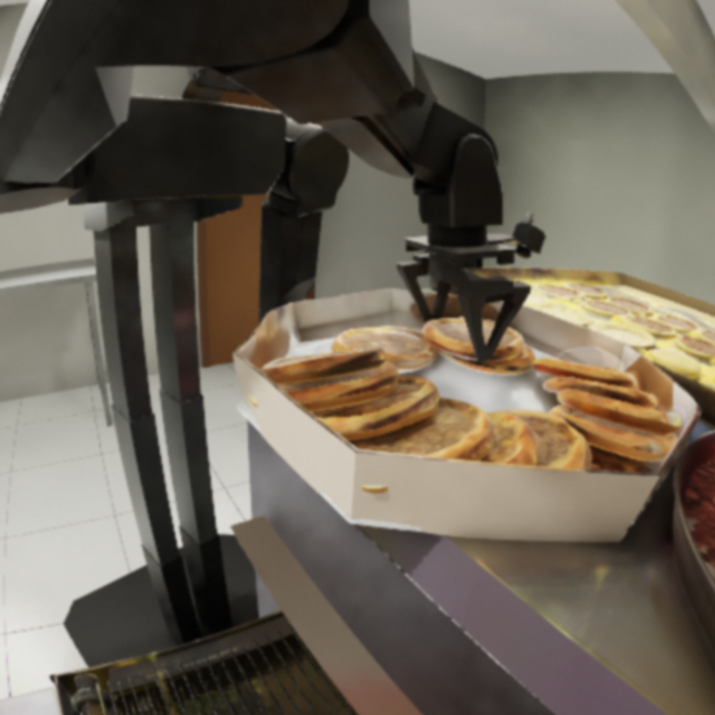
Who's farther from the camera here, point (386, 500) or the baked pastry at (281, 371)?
the baked pastry at (281, 371)

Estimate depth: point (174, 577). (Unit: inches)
approximately 29.4in

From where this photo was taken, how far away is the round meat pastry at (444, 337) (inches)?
approximately 16.5in

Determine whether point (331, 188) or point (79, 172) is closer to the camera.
point (79, 172)

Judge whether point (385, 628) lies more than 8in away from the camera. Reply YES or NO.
YES

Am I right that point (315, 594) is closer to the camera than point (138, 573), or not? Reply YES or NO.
YES

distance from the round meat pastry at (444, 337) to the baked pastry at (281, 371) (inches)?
approximately 7.2in

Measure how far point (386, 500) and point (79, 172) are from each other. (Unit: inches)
approximately 16.3in

